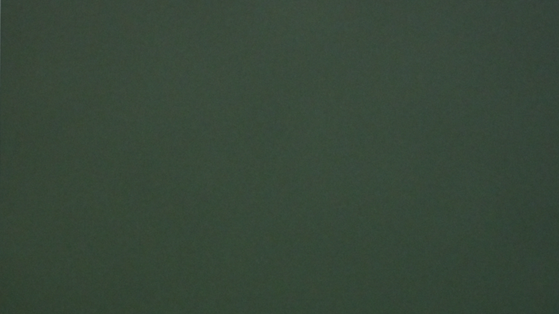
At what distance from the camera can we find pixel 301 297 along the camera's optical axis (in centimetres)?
311.3

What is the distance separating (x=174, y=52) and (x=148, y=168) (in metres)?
0.20

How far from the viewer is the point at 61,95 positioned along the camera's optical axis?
9.831 ft

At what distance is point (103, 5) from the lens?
9.795ft

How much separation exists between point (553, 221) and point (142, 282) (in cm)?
71.8

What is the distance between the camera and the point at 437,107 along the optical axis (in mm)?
3100

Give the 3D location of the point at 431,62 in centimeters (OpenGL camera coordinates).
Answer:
(25.6, 16.0, -308.7)

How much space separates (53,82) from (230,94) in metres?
0.29

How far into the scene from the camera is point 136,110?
9.907 ft

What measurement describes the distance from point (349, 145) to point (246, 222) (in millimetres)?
217

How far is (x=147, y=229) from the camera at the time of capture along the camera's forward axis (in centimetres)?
305.3

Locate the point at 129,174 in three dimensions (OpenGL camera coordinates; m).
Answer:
(-0.250, -0.029, -3.034)

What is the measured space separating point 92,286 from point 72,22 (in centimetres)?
44.4

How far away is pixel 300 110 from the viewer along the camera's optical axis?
3.06 m

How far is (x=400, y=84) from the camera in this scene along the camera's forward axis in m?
3.08

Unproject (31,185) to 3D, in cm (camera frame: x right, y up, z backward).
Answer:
(-40.9, -4.7, -301.1)

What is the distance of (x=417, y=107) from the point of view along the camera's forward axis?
10.154 feet

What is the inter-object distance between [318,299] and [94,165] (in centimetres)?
44.9
